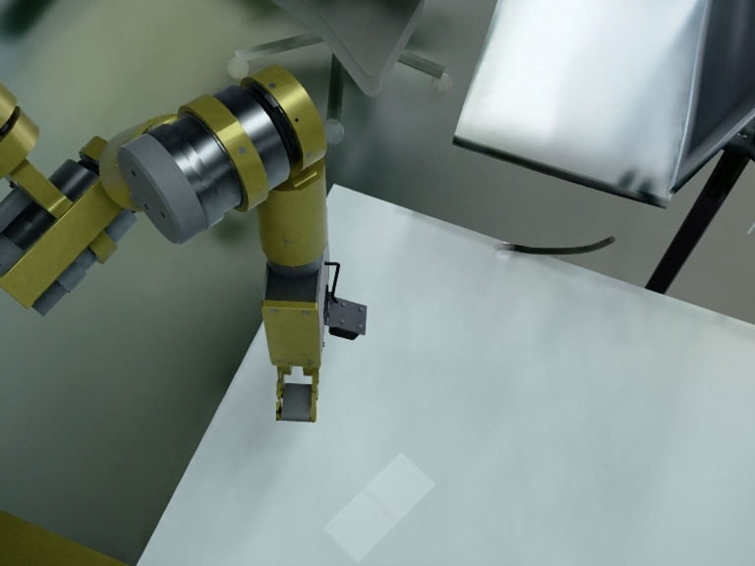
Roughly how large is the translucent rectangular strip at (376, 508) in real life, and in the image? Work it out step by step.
True span ≈ 11.1 cm
Edges: (340, 545), (418, 467)
Span in the image = √((418 − 340)² + (545 − 467)²) = 110 px
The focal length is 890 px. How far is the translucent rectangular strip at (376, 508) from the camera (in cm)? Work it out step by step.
Depth = focal length × true span ÷ span in the image = 890 × 11.1 ÷ 110 = 89.8 cm
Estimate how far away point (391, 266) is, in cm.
103.6
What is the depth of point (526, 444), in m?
0.932
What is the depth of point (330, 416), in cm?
93.9
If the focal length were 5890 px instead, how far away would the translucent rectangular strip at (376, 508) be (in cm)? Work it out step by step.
Depth = focal length × true span ÷ span in the image = 5890 × 11.1 ÷ 110 = 594.4 cm
